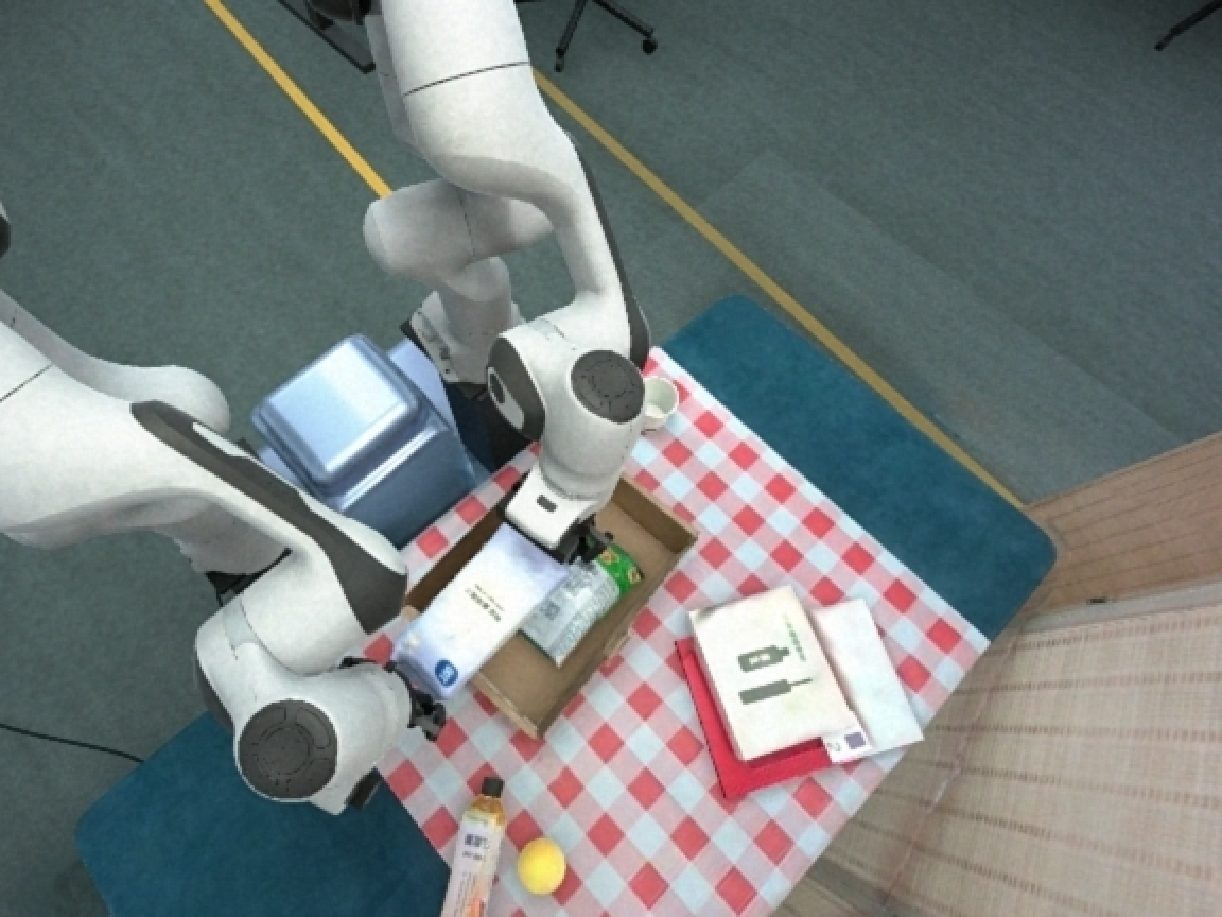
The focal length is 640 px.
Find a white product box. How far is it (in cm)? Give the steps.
Location: (773, 697)
Opposite edges: (719, 703), (827, 663)
Size in the image = √((827 − 719)² + (703 − 663)²) = 115 px
Real size ≈ 17.0 cm
Distance = focal length × real size / size in the image = 640 × 17.0 / 115 = 94.6 cm
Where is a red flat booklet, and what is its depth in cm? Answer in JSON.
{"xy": [756, 775], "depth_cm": 89.9}
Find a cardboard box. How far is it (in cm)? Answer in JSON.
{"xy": [514, 665], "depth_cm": 96.0}
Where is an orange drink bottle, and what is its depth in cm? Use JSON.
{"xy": [472, 839], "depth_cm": 82.8}
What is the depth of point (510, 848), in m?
0.876
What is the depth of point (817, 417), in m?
1.120
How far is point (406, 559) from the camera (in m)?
1.020
